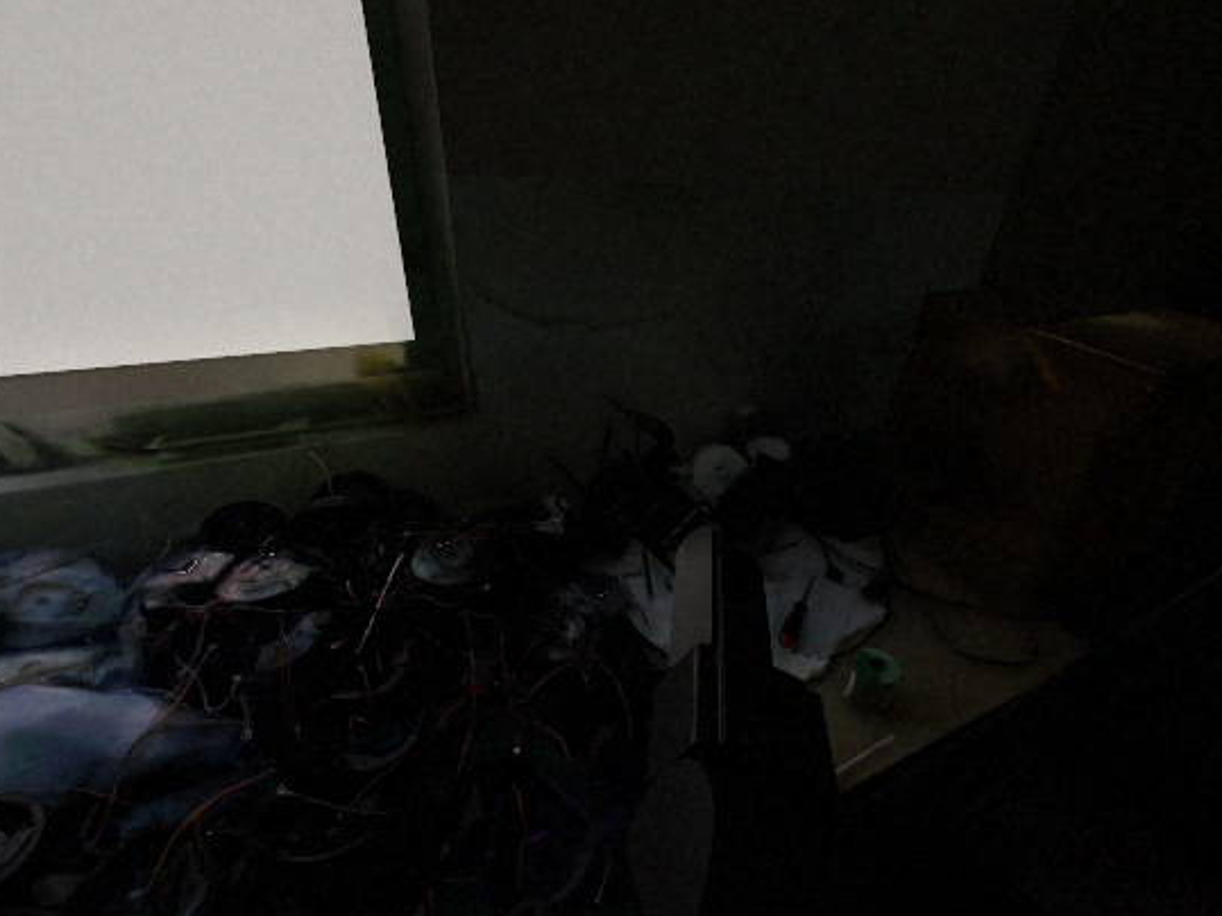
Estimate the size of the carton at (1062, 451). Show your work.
True span ≈ 55.3 cm
Opposite edges: (1014, 605), (1113, 294)
Span in the image = sqrt((1113 - 1014)^2 + (605 - 294)^2) = 326 px
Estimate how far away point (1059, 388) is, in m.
0.789
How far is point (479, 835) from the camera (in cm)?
54.7
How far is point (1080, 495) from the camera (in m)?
0.795
